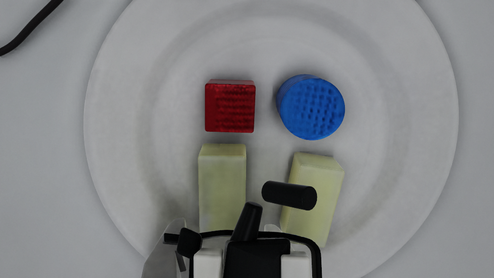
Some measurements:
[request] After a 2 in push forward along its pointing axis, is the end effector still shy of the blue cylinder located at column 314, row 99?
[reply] No.
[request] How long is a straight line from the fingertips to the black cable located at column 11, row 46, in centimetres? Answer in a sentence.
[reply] Measured at the fingertips, my distance to the black cable located at column 11, row 46 is 12.2 cm.
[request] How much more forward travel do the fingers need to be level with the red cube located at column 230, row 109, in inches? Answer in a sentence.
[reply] The fingertips would draw level with the red cube located at column 230, row 109 after a forward move of 1.0 in.
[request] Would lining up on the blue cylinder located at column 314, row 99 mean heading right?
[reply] Yes.
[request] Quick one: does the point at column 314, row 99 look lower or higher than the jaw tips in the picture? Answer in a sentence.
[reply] The point at column 314, row 99 is higher in the picture.
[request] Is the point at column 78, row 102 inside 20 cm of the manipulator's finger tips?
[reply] Yes.
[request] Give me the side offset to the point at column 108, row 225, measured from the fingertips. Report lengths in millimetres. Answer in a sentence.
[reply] The lateral shift required before the jaws line up with the point at column 108, row 225 is 67 mm to the left.
